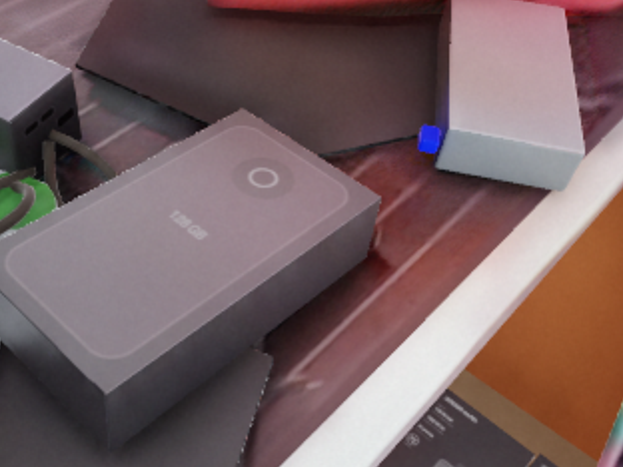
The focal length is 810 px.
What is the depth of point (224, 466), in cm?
33.0
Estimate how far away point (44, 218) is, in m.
0.358
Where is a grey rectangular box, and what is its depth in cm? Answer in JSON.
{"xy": [486, 108], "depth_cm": 44.1}
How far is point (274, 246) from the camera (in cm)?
35.4
